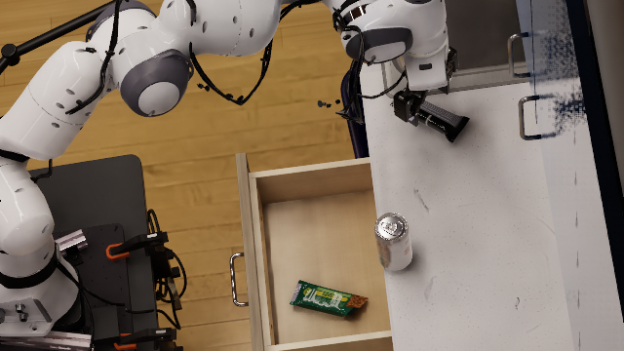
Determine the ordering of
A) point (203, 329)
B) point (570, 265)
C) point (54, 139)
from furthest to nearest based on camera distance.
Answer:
point (203, 329), point (54, 139), point (570, 265)

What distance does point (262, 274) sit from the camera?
14.373 ft

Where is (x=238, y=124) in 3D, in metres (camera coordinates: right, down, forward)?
(-0.160, -0.111, 5.516)

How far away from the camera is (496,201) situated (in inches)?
170.78

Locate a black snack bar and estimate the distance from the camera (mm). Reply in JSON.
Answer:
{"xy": [442, 125], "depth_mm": 4407}

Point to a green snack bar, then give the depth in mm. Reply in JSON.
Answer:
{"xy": [331, 301], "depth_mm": 4417}

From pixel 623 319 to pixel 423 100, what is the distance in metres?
1.76

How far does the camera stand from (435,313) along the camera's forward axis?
4.23m

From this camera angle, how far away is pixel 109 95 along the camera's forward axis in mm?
5592

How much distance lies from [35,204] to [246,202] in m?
0.50

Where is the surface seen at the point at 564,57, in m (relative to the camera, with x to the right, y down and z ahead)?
(0.295, -0.139, 2.969)

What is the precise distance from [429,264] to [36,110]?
2.418 ft

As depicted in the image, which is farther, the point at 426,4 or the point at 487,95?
the point at 487,95

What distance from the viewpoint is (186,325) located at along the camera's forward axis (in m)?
5.26

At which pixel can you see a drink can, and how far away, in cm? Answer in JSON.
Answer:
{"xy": [390, 222], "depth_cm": 421.4}

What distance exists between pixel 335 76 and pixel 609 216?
2914 mm

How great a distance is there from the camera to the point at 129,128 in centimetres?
553.9

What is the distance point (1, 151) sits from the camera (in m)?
4.08

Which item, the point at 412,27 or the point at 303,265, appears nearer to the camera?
the point at 412,27

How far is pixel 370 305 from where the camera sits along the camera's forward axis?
4.43 m
